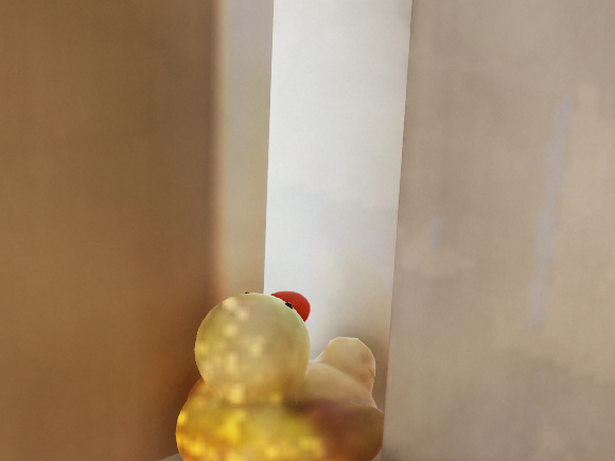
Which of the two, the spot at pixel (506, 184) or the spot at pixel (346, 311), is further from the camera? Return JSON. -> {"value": "spot at pixel (346, 311)"}
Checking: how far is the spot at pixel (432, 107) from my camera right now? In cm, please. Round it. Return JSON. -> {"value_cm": 37}
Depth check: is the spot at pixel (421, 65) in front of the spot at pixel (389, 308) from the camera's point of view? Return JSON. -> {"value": true}
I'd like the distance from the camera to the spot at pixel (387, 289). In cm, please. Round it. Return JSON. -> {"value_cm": 46}
